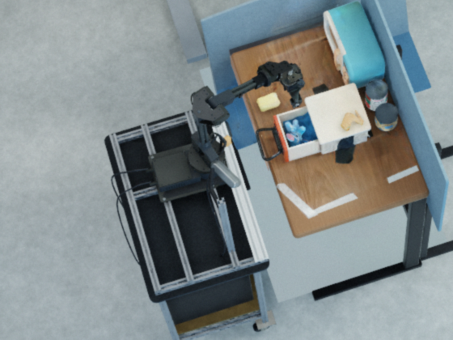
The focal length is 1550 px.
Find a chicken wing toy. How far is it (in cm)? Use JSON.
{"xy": [349, 117], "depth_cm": 427.4}
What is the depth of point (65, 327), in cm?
490.0
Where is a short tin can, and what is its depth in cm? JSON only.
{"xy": [383, 116], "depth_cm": 434.7}
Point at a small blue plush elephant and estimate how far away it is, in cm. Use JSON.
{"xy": [294, 134], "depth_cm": 431.5}
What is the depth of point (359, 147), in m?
4.37
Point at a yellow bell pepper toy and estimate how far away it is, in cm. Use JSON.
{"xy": [268, 102], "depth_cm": 439.9}
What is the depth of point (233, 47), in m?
4.53
